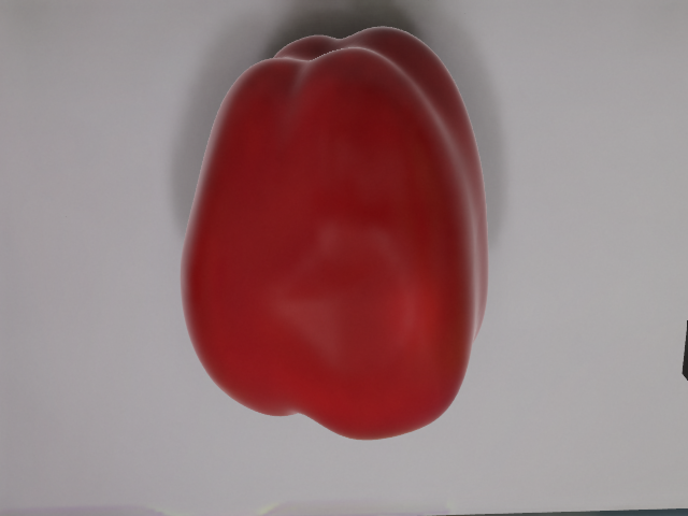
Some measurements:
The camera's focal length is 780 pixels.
So how far away from us is the red pepper located at (306, 183) in this picture, in centimeters? Number only.
16.5
From the camera, how far is the spot at pixel (302, 262), in centimeters? Number only.
16.9
Tell me if the spot at pixel (225, 385) is beyond 40 cm from the camera.
No.
I'm checking: the spot at pixel (232, 87) further than 13 cm from the camera?
Yes.
please estimate depth for the spot at pixel (269, 147)
Give it in centimeters. Number only.
17.0
